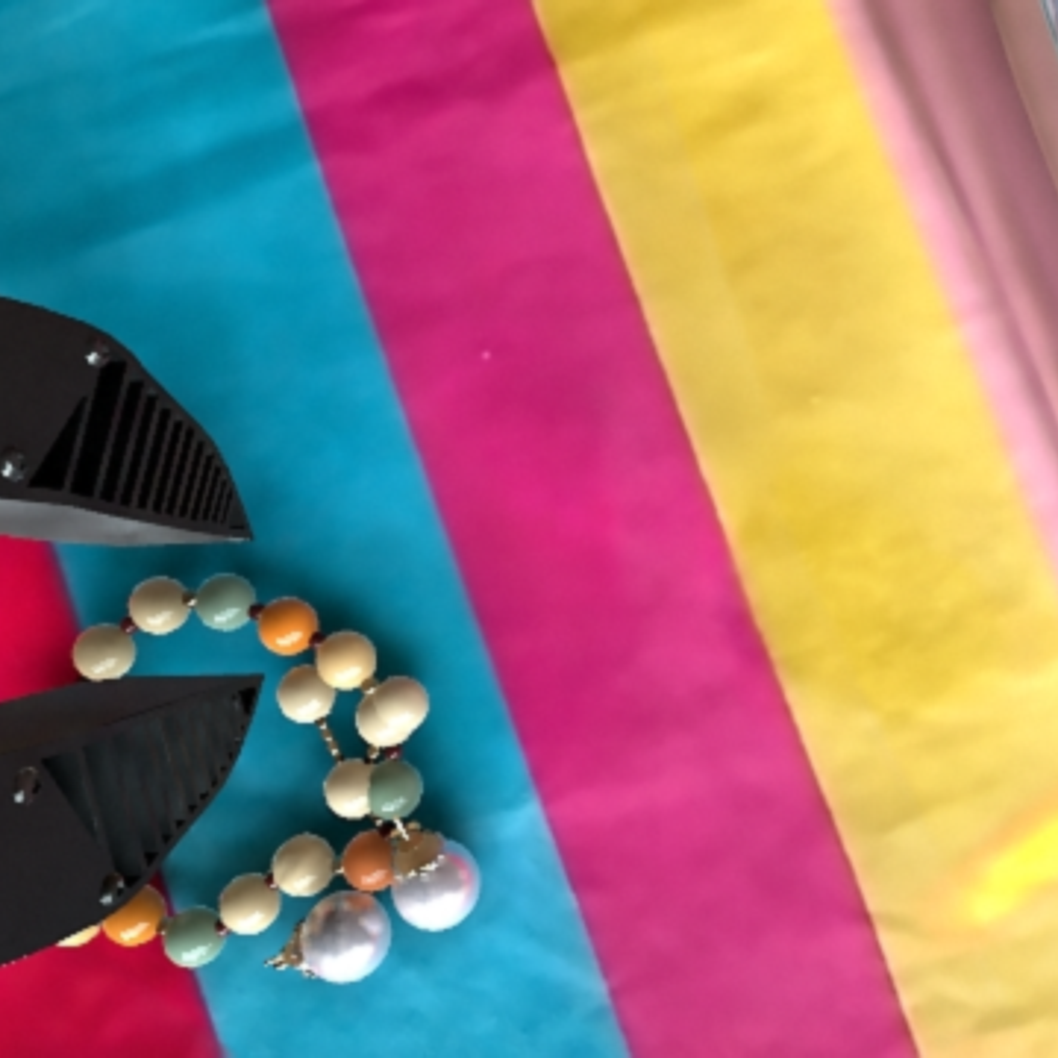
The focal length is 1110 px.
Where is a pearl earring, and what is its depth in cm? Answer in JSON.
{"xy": [445, 880], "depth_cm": 17.5}
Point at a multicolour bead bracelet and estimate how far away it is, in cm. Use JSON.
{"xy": [398, 706], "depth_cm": 18.0}
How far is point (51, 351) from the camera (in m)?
0.13
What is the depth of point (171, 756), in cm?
15.0
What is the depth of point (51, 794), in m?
0.13
